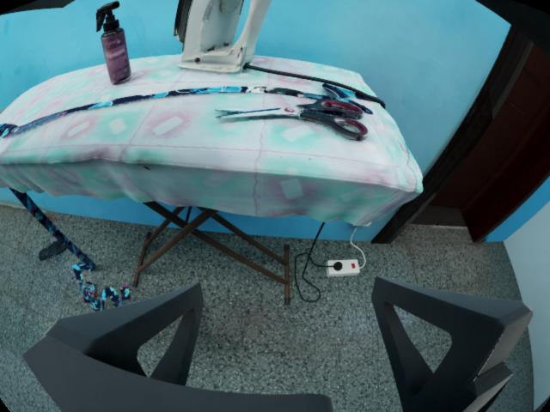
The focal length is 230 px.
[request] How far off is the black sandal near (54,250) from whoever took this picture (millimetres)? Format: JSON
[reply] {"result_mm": 867}
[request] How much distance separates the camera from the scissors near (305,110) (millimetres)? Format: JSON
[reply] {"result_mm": 277}
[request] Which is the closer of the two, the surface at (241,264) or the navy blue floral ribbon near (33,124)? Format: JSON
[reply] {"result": "navy blue floral ribbon near (33,124)"}
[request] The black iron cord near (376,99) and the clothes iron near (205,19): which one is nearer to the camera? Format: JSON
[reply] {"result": "clothes iron"}
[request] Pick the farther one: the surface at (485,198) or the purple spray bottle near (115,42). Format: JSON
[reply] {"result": "surface at (485,198)"}
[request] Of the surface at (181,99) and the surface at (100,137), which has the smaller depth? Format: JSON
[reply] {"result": "surface at (100,137)"}
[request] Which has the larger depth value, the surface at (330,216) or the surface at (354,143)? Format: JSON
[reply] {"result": "surface at (330,216)"}
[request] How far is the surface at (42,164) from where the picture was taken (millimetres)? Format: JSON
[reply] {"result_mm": 197}
